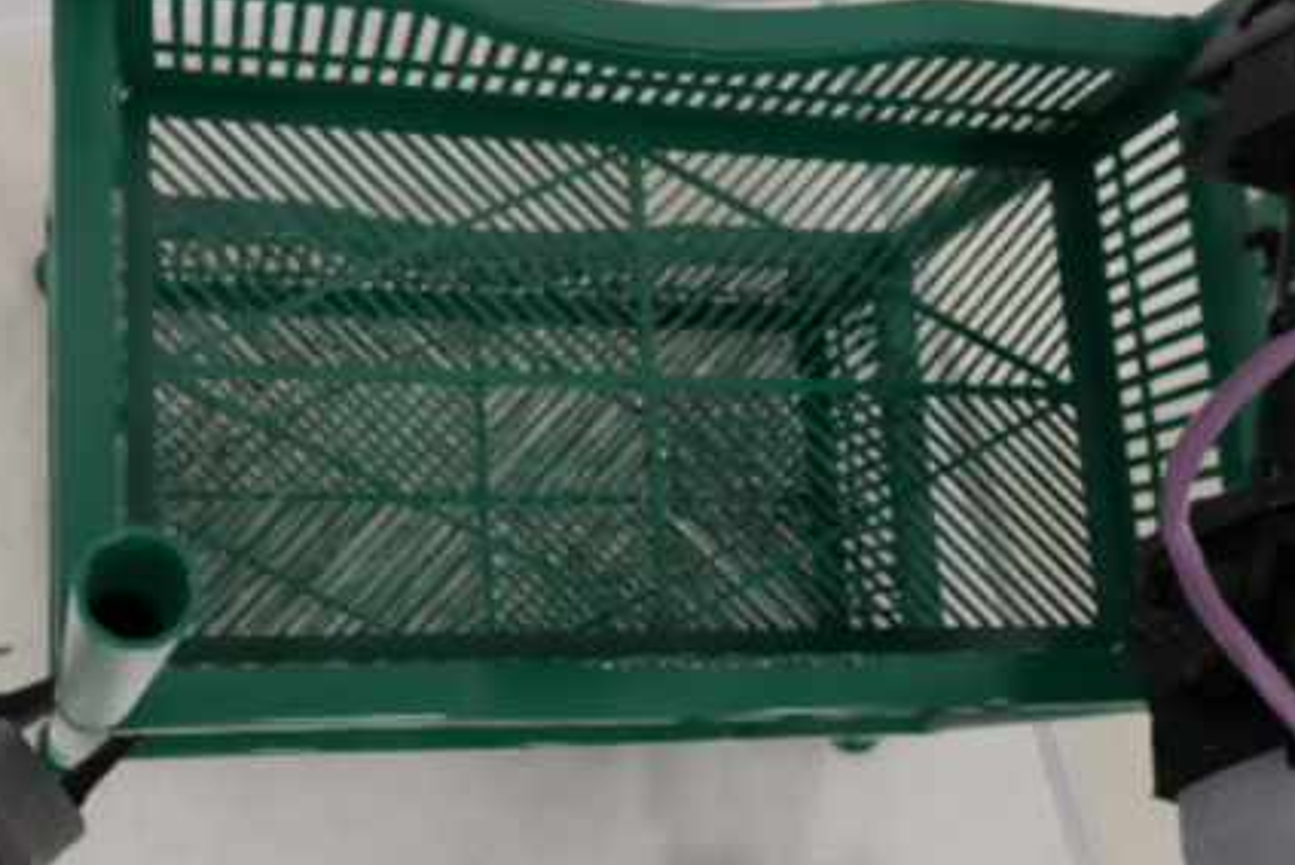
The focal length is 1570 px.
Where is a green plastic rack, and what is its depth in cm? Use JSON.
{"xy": [401, 670], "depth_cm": 45.1}
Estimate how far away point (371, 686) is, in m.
0.448
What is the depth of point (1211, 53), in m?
0.481
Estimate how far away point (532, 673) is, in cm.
46.9
